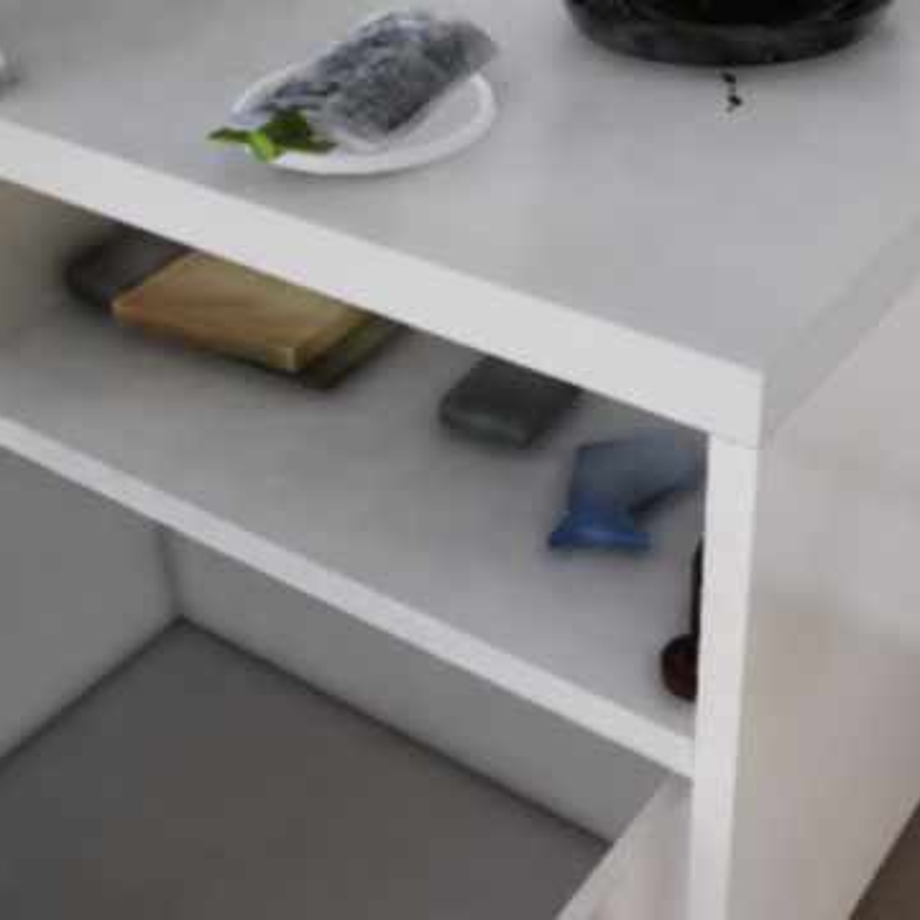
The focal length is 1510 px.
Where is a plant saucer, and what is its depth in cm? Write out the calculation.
Position in the image: (688, 49)
Edge pixels: (580, 33), (873, 33)
Span in the image = 873 - 580 = 293 px
Real span: about 14.3 cm
Depth = focal length * real span / span in the image = 1510 * 14.3 / 293 = 73.7 cm
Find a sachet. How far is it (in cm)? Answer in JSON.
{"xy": [389, 80], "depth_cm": 66.1}
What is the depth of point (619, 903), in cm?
67.2
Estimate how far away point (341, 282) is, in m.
0.62
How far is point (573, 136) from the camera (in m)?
0.67
